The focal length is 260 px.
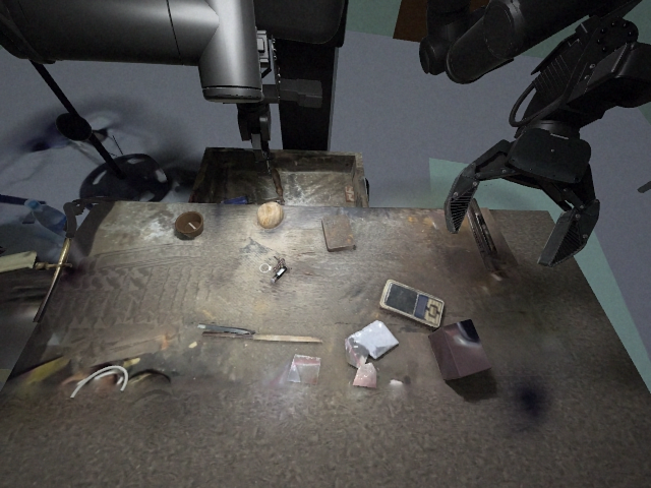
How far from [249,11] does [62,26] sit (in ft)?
0.599

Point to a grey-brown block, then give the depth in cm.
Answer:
(336, 226), 59.2 cm

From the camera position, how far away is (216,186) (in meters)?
0.801

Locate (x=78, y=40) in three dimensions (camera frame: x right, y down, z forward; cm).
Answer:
(-24.7, -20.5, 26.3)

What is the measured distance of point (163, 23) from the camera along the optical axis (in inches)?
10.72

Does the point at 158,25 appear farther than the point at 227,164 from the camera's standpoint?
No

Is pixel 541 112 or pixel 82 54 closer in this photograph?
pixel 82 54

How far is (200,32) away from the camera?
11.23 inches

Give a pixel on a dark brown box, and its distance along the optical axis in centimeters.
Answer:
(451, 358), 42.4 centimeters

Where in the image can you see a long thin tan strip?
(310, 339)

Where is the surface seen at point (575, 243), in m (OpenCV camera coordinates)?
(0.291, -0.001, 0.305)

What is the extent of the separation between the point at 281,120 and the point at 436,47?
1.431 feet

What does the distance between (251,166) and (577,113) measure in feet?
2.484

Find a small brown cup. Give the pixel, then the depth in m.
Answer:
(197, 222), 0.591 m

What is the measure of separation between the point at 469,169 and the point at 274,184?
60.7 centimetres

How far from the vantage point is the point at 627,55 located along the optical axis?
19.7 cm

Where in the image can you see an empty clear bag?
(299,368)

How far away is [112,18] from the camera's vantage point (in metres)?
0.259

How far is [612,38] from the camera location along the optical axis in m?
0.257

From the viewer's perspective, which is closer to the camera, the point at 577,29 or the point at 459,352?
the point at 577,29

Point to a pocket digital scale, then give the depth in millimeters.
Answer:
(419, 314), 499 millimeters

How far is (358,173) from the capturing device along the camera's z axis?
76.8 cm

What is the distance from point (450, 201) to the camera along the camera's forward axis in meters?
0.329
